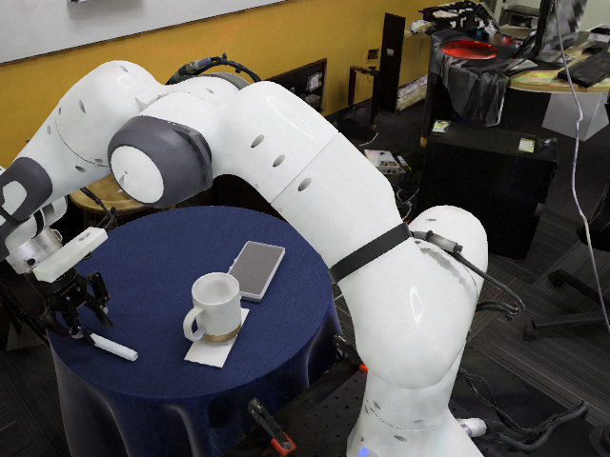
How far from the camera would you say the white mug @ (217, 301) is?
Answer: Roughly 1072 millimeters.
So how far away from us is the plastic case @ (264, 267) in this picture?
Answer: Maybe 1194 millimeters.
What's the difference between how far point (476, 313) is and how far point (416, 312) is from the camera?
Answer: The gap is 1642 millimeters.
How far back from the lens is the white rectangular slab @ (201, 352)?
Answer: Maybe 1020 millimeters.
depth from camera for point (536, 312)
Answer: 2161 millimeters.
